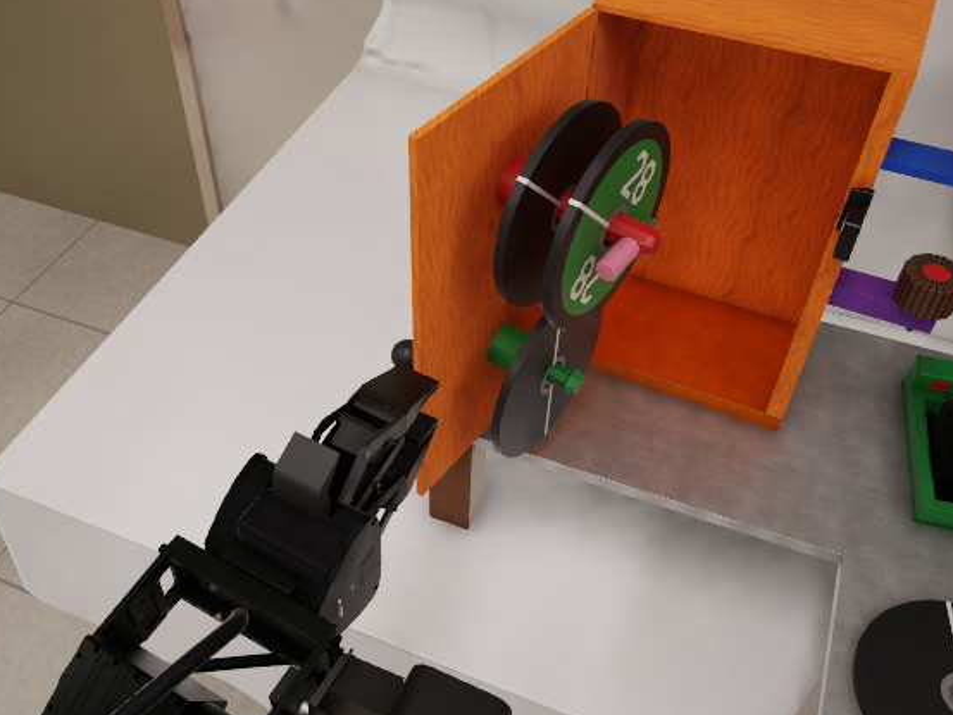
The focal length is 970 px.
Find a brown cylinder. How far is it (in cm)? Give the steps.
Pixel: (919, 283)
Endpoints: (915, 316), (945, 256)
Apparent size = sqrt((945 - 915)**2 + (316 - 256)**2) = 67 px
Actual size ~ 4.8 cm
Depth = focal length * actual size / apparent size = 970 * 4.8 / 67 = 69.5 cm
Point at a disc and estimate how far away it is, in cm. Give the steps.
Pixel: (643, 152)
Endpoints: (557, 327), (653, 119)
Apparent size = sqrt((653 - 557)**2 + (327 - 119)**2) = 229 px
Actual size ~ 13.6 cm
Depth = focal length * actual size / apparent size = 970 * 13.6 / 229 = 57.6 cm
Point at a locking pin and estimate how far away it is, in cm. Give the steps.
Pixel: (624, 248)
Endpoints: (599, 276), (634, 241)
Apparent size = sqrt((634 - 599)**2 + (276 - 241)**2) = 49 px
Actual size ~ 3.1 cm
Depth = focal length * actual size / apparent size = 970 * 3.1 / 49 = 61.4 cm
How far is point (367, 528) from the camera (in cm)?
46.9
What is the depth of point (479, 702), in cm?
41.1
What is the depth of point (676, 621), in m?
0.844
